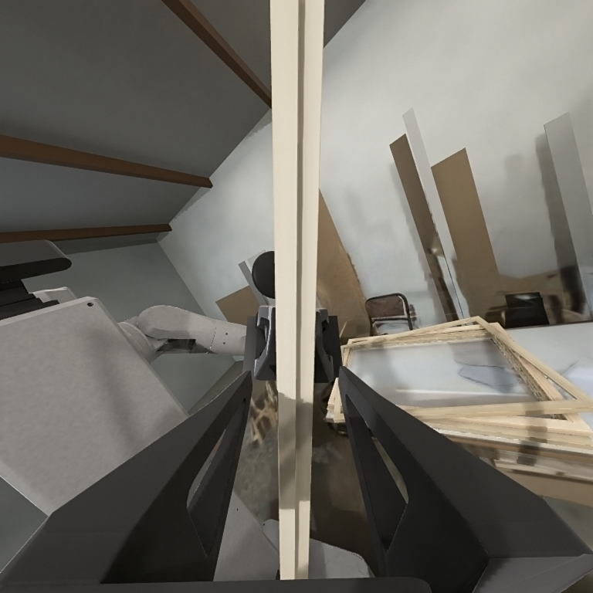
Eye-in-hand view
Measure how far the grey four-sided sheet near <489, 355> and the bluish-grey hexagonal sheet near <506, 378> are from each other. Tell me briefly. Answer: Around 10.8 cm, point to point.
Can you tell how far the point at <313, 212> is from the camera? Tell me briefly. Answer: 8.8 cm, roughly.
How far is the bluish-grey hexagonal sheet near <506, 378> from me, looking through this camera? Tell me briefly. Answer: I'd estimate 55.8 cm.
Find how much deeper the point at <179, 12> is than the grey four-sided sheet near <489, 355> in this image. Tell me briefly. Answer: by 25.5 cm
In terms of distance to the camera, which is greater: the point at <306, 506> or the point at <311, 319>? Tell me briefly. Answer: Farther: the point at <306, 506>
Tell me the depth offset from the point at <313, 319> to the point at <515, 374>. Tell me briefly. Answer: About 46.2 cm further away.
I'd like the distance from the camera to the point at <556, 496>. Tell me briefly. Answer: Looks like 51.0 cm.
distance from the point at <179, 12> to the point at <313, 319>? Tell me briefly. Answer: Estimated: 177.5 cm.
